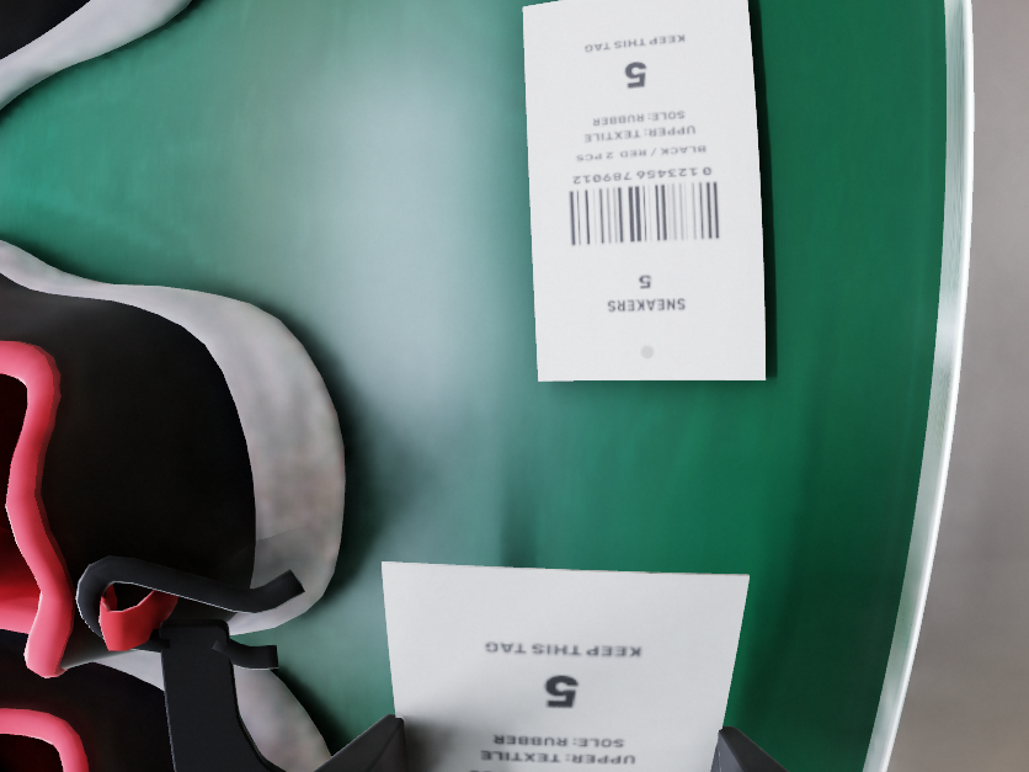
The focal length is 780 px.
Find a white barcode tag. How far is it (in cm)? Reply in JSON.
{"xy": [539, 734], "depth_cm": 10.5}
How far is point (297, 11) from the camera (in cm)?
15.7
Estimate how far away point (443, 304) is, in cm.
16.4
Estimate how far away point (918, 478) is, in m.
0.143
